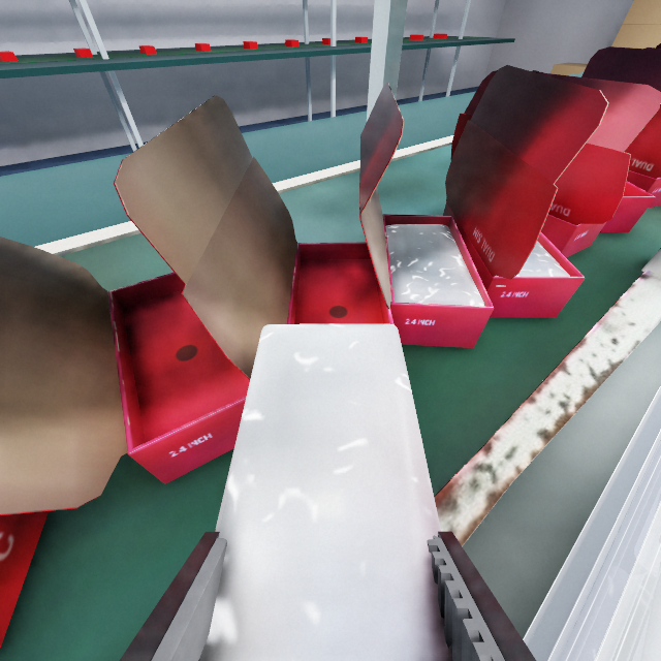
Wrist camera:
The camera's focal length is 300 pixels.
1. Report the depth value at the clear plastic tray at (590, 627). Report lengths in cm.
10.5 cm
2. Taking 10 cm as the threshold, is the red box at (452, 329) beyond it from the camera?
yes
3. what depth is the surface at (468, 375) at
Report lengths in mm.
218 mm
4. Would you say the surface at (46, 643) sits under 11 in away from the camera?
yes
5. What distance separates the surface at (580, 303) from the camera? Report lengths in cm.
27.2 cm
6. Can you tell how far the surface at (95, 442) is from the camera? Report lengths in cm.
12.9 cm
